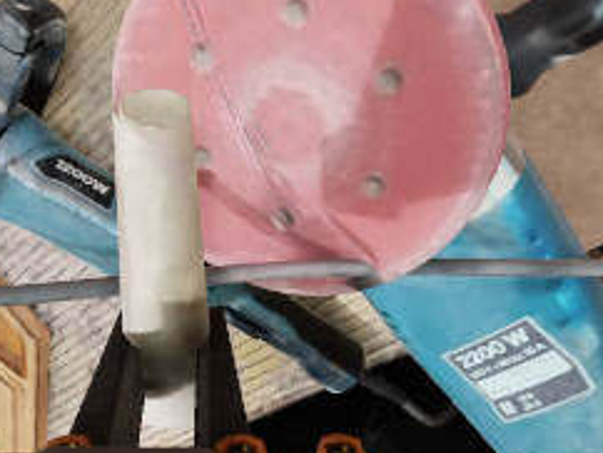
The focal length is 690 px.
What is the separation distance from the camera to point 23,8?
1.122 ft

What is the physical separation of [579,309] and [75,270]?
0.351 metres

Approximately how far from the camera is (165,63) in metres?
0.256

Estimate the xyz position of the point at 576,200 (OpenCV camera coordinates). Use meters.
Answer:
(0.143, -0.012, 0.392)

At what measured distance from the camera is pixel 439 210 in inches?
10.00

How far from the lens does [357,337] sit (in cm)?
46.3

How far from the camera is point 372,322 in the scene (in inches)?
17.93

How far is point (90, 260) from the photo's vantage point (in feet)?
1.308

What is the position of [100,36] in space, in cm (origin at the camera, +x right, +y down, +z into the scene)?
(-12.6, -11.9, 43.1)

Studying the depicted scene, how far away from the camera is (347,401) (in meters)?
0.910

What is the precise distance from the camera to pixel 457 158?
245mm

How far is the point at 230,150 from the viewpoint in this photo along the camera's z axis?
26.5cm

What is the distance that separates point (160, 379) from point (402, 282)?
172 millimetres

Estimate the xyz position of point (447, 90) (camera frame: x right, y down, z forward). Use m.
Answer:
(0.046, -0.043, 0.236)
